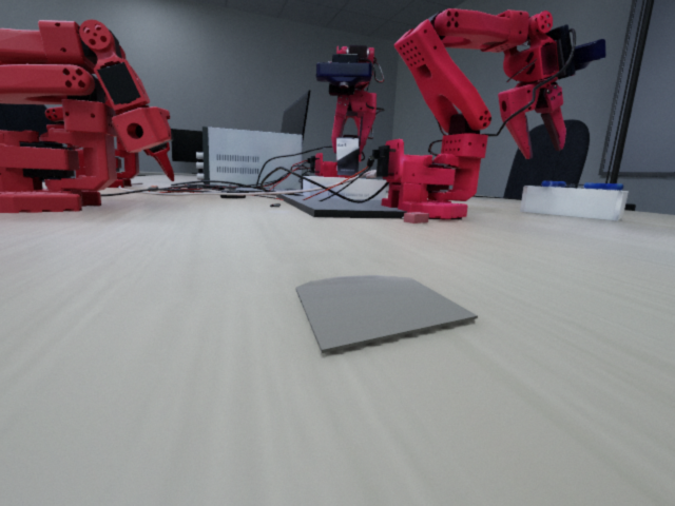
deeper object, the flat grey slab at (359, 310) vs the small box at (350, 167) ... the small box
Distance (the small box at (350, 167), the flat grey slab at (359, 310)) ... 517 mm
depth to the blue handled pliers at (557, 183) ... 607 mm
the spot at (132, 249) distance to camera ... 206 mm
